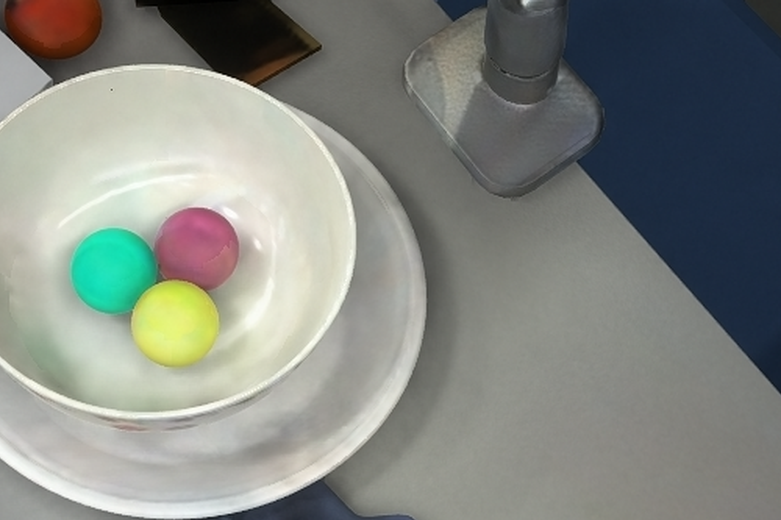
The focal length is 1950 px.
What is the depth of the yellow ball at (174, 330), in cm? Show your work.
Real size ≈ 3.9 cm
Edge pixels: (174, 279), (174, 366)
Apparent size = 366 − 279 = 87 px
Depth = focal length × real size / apparent size = 1950 × 3.9 / 87 = 87.4 cm
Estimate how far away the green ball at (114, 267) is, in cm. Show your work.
Real size ≈ 3.9 cm
Edge pixels: (82, 300), (143, 239)
Apparent size = √((143 − 82)² + (300 − 239)²) = 86 px
Depth = focal length × real size / apparent size = 1950 × 3.9 / 86 = 88.4 cm
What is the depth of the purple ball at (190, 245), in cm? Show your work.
Real size ≈ 3.9 cm
Edge pixels: (156, 235), (238, 259)
Apparent size = √((238 − 156)² + (259 − 235)²) = 85 px
Depth = focal length × real size / apparent size = 1950 × 3.9 / 85 = 89.5 cm
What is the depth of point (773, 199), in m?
1.301
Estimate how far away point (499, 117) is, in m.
0.963
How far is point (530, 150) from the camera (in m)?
0.955
